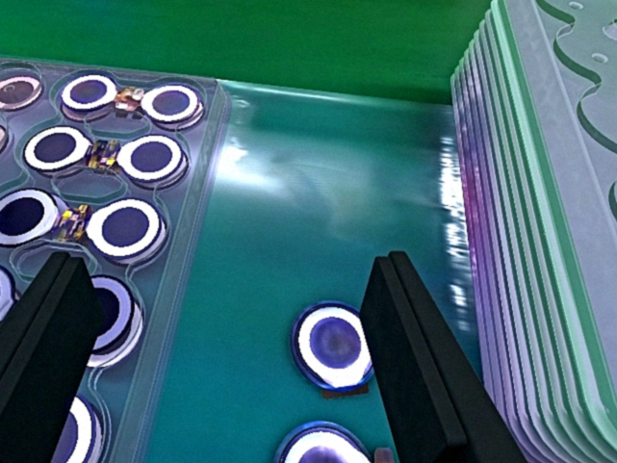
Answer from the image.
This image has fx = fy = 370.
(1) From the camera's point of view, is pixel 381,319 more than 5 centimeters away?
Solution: yes
